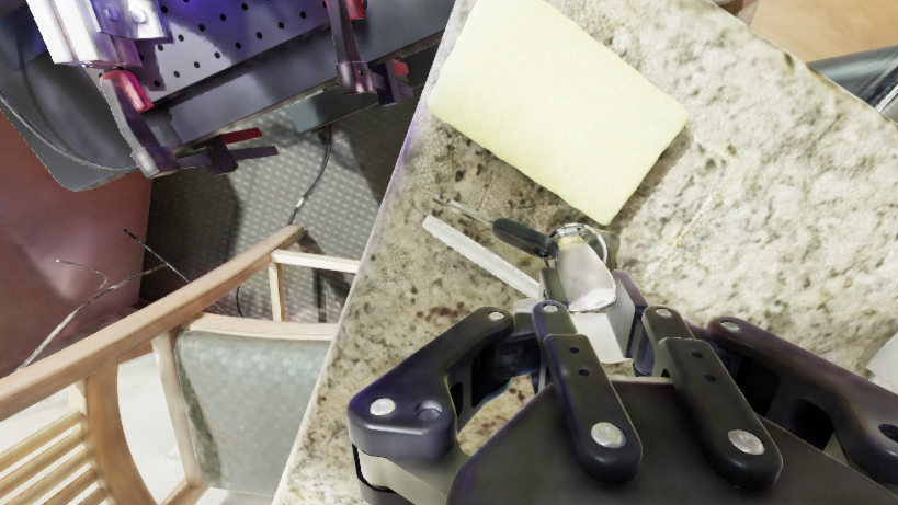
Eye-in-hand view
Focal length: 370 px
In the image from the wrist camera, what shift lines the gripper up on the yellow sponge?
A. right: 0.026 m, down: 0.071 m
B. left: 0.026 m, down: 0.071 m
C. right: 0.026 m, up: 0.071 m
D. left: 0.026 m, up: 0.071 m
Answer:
D. left: 0.026 m, up: 0.071 m
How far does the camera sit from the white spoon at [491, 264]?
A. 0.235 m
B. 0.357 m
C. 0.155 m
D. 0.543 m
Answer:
A. 0.235 m
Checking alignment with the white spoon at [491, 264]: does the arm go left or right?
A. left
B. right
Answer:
A. left
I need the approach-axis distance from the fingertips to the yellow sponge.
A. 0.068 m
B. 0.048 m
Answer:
B. 0.048 m
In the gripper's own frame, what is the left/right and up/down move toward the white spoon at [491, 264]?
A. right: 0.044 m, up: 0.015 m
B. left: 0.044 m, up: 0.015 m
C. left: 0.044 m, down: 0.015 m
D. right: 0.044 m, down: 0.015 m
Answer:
C. left: 0.044 m, down: 0.015 m
